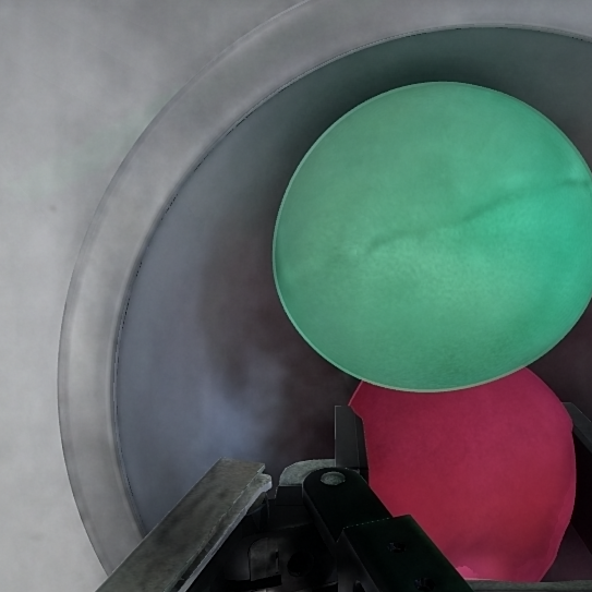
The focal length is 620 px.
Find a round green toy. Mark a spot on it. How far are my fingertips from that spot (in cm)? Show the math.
Where the fingertips would meet: pixel (449, 435), depth ≈ 17.0 cm
Round green toy: pixel (402, 289), depth ≈ 10.9 cm
Forward = object depth − fingertip depth = 10.9 − 17.0 = -6.1 cm
Right of the fingertips ≈ -2.0 cm
Down from the fingertips ≈ -3.4 cm
Straight-line distance = √(forward² + right² + down²) = √((-6.1)² + (-2.0)² + (-3.4)²) = 7.3 cm
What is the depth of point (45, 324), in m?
0.120
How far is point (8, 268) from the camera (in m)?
0.119
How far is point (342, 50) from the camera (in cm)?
11.2
